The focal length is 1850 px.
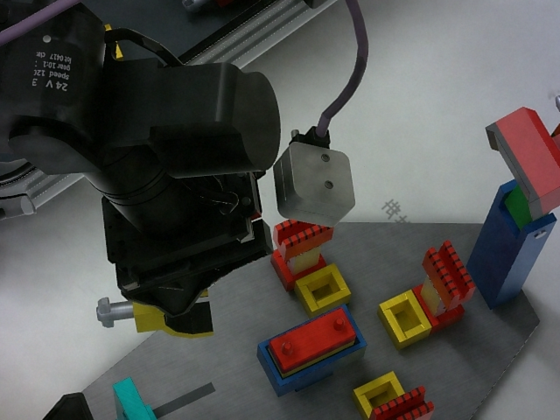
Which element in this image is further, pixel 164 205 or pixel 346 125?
pixel 346 125

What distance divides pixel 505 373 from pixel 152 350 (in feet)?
0.899

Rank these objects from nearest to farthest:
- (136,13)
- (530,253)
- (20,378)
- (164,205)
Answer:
(164,205) < (530,253) < (20,378) < (136,13)

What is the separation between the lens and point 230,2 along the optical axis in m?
1.508

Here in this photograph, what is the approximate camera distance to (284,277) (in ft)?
4.647

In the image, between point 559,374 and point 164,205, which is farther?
point 559,374

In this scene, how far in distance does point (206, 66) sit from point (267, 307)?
0.443 m

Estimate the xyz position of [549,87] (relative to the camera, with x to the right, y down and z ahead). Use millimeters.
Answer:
(223, -101, 1523)

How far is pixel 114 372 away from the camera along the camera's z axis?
1407mm

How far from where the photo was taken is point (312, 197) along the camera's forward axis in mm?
1101

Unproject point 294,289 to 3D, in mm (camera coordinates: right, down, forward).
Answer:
(11, 61, 1433)

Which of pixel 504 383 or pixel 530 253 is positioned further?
pixel 504 383

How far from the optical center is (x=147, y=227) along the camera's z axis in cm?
111.7

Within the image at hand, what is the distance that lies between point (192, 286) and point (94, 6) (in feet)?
1.279

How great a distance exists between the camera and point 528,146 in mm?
1174

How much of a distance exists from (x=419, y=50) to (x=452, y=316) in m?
0.245

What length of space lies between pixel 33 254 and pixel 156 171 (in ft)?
1.313

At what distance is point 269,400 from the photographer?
4.606ft

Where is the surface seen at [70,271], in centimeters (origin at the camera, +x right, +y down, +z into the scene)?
(-16.4, 4.8, 144.9)

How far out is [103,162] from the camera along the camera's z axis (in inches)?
41.37

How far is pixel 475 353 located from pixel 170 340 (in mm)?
235

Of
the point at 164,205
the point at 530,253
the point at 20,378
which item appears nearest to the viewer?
the point at 164,205

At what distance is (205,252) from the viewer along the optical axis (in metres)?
1.145
